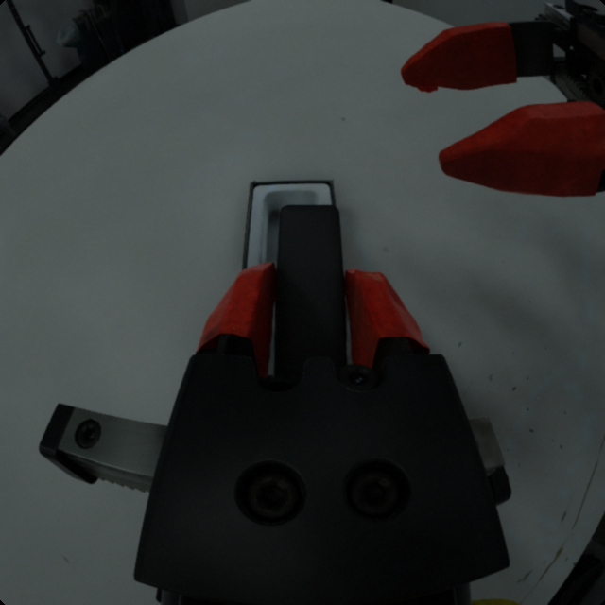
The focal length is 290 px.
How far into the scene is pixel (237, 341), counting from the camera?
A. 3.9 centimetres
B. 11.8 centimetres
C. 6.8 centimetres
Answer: C
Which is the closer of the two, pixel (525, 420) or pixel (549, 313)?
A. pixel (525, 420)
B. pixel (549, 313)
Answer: A
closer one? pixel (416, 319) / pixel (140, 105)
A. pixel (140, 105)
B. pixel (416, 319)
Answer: B
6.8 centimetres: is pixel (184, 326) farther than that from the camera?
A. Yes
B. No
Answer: A
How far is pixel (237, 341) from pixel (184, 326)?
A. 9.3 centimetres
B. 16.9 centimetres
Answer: A
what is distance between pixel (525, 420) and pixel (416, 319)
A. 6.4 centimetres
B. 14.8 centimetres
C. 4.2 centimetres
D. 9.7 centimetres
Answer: D
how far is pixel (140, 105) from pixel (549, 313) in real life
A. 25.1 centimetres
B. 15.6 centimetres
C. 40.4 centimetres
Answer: C
